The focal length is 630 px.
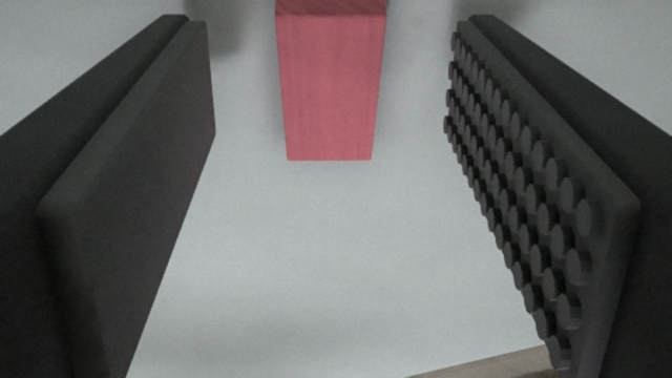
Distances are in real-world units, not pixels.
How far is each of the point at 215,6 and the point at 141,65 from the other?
4.0cm

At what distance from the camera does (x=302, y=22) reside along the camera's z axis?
10.6cm

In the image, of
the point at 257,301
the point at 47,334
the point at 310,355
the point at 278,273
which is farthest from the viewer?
the point at 310,355

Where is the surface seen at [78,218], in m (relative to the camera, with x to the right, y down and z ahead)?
(-0.019, 0.002, 0.048)

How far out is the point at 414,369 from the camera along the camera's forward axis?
11.95 inches

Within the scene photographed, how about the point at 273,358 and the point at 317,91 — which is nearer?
the point at 317,91

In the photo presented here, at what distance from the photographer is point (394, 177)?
0.161 meters

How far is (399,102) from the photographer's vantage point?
13.6cm

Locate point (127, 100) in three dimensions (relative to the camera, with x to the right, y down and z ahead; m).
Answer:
(-0.022, -0.010, 0.068)

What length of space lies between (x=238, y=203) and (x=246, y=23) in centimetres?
6.5

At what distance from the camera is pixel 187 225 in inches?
7.09

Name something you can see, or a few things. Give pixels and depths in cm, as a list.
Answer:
- pink domino (321, 97): 12.3 cm

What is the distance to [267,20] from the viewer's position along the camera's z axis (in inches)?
4.56

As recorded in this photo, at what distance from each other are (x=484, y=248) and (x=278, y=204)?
0.068 metres

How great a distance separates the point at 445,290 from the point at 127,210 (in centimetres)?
17.7

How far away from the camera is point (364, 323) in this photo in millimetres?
250

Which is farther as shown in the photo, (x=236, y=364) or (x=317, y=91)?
(x=236, y=364)

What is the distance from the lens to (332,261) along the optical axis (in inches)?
7.96
